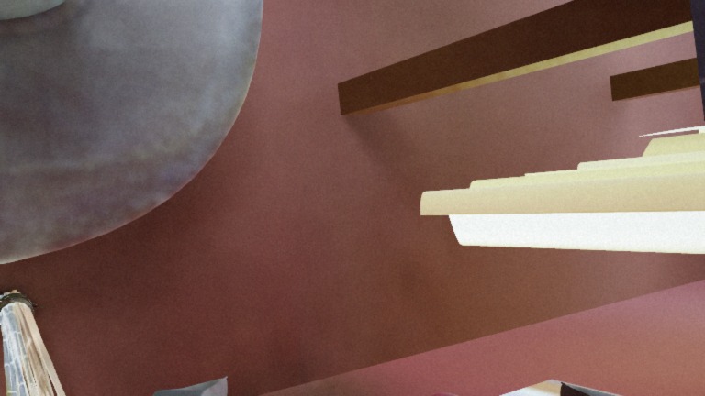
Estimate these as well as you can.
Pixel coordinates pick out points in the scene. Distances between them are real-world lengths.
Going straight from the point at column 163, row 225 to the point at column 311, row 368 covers 25.1 cm.
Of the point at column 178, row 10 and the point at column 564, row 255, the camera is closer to the point at column 178, row 10.
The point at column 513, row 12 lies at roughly 103.8 cm from the camera.
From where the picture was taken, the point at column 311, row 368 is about 85.9 cm away.
